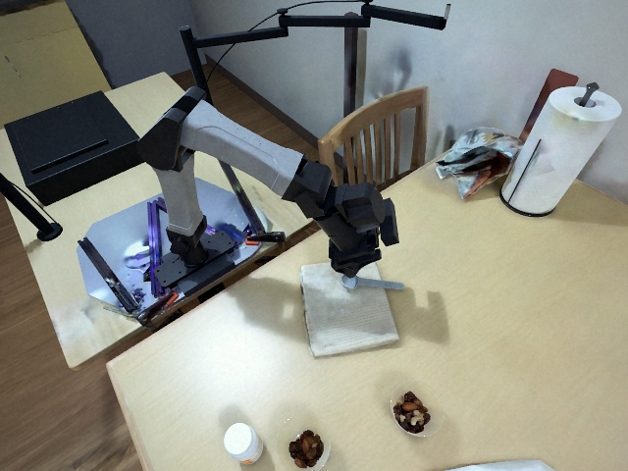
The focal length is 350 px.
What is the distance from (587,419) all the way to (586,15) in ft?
3.114

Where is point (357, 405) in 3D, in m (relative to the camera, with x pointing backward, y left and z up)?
(-0.651, -0.082, -0.320)

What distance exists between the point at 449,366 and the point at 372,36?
1.375 metres

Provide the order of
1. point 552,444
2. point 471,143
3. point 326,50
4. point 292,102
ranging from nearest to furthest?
1. point 552,444
2. point 471,143
3. point 326,50
4. point 292,102

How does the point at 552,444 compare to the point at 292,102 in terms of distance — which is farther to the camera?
the point at 292,102

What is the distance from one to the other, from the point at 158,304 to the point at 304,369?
0.379 metres

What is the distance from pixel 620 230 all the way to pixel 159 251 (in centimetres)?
118.6

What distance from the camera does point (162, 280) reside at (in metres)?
0.838

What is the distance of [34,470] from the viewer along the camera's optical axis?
1272 mm

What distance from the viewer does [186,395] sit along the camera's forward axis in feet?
2.226

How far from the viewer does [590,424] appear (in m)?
0.612

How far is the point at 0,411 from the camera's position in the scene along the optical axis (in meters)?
1.409

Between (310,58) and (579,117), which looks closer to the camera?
(579,117)

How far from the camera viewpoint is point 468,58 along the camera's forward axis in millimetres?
1190

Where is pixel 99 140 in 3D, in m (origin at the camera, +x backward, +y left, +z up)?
(-1.127, 0.698, 0.308)

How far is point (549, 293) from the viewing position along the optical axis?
77.6 centimetres

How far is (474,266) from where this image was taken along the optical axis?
0.832m
